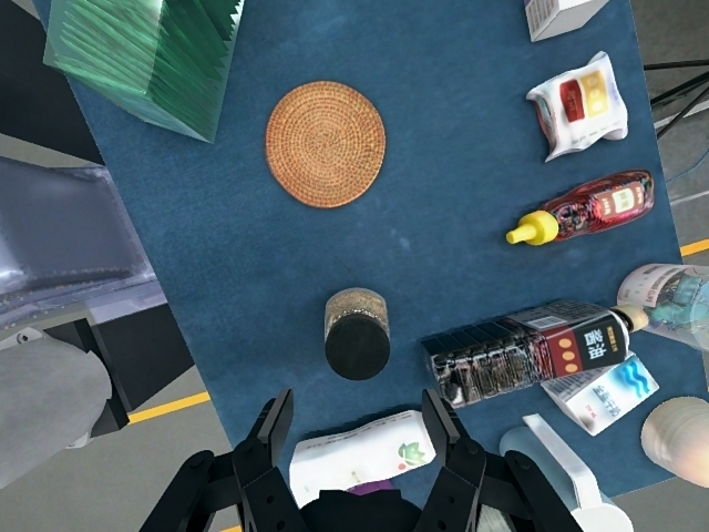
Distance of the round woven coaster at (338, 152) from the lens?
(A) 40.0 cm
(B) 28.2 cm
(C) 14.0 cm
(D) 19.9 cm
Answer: B
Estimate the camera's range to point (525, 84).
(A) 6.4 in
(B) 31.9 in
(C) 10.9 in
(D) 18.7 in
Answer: C
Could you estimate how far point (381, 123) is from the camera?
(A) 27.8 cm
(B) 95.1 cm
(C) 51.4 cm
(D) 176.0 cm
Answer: A
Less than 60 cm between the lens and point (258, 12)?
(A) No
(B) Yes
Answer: B
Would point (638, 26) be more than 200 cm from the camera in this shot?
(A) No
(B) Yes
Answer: A
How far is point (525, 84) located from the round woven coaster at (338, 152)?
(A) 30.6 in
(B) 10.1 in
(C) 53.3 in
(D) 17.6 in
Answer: B
